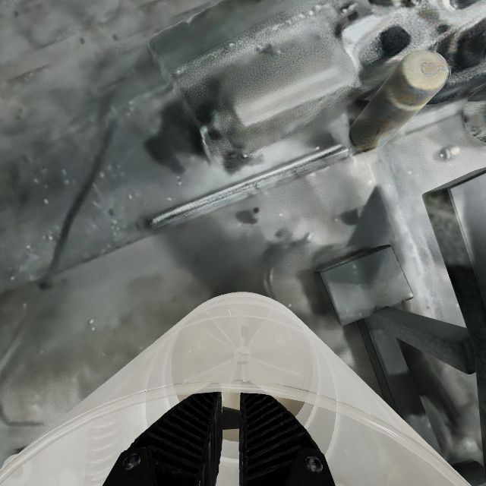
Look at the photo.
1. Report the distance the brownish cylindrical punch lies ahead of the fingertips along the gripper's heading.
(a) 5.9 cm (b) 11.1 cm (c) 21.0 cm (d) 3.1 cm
d
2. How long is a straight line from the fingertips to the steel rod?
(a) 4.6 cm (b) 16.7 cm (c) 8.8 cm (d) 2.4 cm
b
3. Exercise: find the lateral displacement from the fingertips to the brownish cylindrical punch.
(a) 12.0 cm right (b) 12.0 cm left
a
